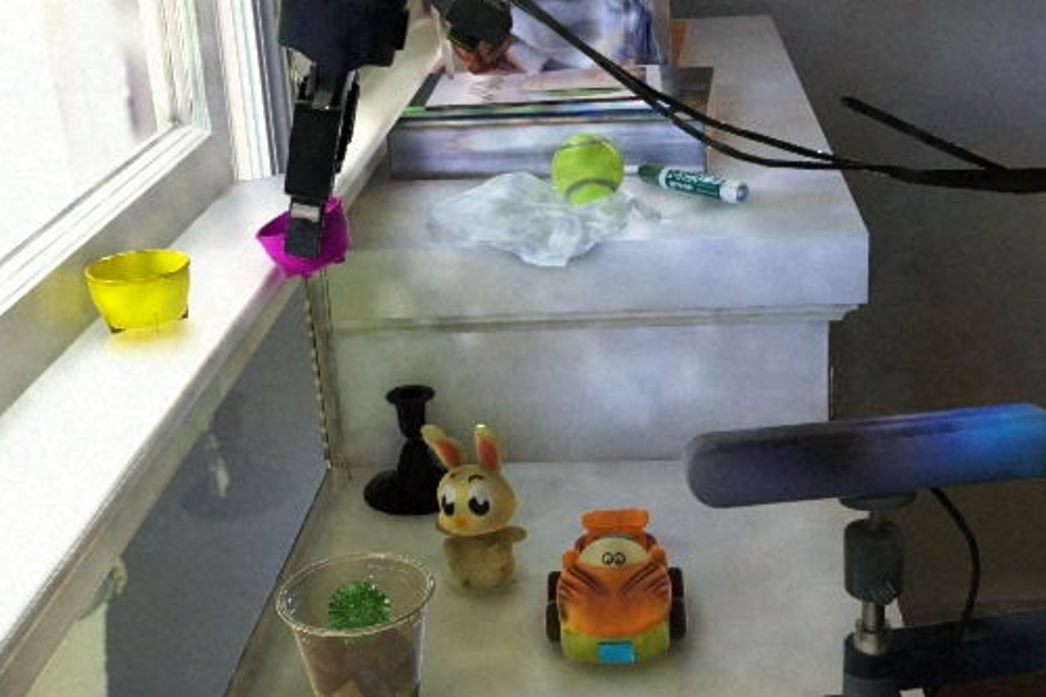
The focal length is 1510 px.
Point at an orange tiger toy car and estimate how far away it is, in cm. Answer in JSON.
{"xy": [593, 601], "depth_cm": 102.8}
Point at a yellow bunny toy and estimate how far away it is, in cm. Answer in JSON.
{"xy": [486, 534], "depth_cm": 112.3}
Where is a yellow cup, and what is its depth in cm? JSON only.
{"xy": [128, 291], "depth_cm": 84.0}
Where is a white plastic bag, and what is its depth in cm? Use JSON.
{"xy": [505, 214], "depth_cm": 128.6}
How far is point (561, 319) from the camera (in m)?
1.27
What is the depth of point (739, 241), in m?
1.23
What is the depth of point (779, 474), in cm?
66.6
